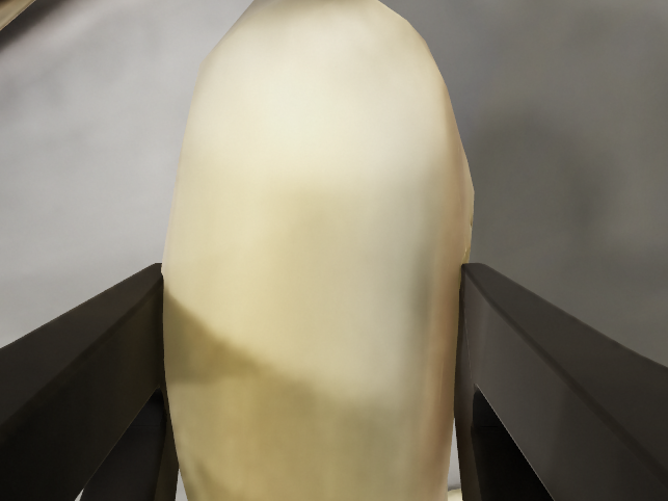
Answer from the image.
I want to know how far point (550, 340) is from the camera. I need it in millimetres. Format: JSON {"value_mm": 62}
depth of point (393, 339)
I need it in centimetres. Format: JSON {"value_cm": 7.4}
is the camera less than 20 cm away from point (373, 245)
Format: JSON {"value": true}
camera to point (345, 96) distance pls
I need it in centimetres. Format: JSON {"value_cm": 7.3}
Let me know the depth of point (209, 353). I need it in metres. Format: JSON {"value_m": 0.074}
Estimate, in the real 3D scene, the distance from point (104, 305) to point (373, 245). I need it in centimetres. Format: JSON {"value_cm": 2.4}
